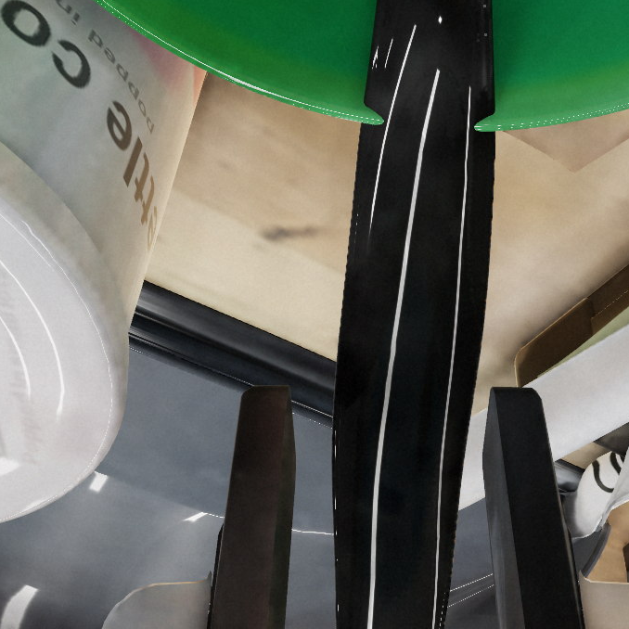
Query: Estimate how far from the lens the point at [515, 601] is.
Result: 10.7 cm
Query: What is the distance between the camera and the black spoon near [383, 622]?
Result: 16.0 cm
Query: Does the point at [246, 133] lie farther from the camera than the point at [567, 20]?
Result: Yes
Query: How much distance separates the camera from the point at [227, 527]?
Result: 11.0 cm
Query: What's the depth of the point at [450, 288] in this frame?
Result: 12.6 cm
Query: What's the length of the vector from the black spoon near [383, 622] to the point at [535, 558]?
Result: 6.1 cm
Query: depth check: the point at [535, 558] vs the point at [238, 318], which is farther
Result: The point at [238, 318]
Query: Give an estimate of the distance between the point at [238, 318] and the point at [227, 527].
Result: 11.6 cm
